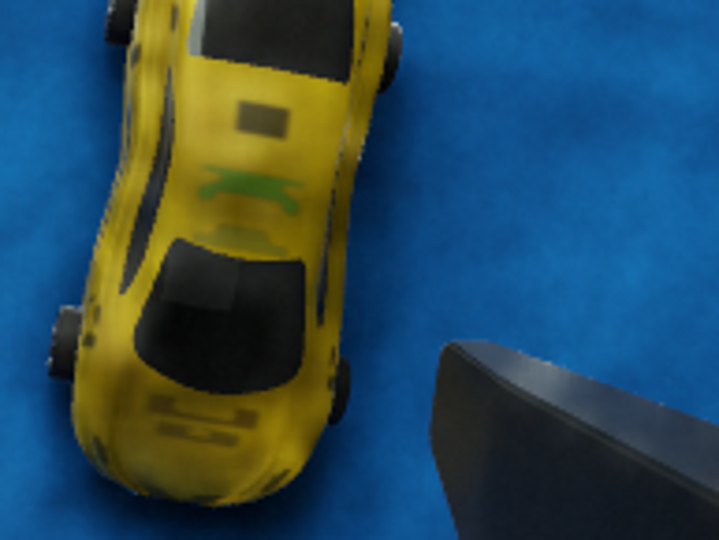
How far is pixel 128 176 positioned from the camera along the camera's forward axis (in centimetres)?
15.7

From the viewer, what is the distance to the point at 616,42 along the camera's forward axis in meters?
0.19

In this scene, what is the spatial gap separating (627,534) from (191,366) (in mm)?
75

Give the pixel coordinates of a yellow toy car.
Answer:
(221, 411)

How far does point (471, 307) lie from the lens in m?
0.18

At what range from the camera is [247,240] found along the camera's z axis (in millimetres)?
155

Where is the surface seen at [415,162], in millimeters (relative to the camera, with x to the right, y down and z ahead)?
(7, -15, 182)

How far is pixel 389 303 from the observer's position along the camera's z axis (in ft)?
0.59

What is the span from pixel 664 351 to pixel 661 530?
0.354 feet

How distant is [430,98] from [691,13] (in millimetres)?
40

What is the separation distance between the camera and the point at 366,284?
0.586ft

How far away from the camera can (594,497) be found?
0.304 ft

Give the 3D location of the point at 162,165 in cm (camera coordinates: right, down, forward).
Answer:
(-2.4, -1.3, 15.4)

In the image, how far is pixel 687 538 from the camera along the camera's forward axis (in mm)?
84
